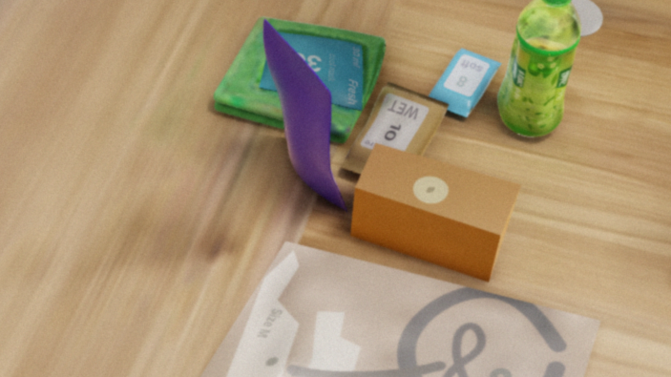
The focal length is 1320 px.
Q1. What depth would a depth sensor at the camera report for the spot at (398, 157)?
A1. Roughly 1.3 metres

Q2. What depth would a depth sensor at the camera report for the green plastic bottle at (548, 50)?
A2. Roughly 1.3 metres

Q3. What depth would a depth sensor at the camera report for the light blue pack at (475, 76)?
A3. Roughly 1.4 metres

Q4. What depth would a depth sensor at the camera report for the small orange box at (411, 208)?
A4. Roughly 1.3 metres

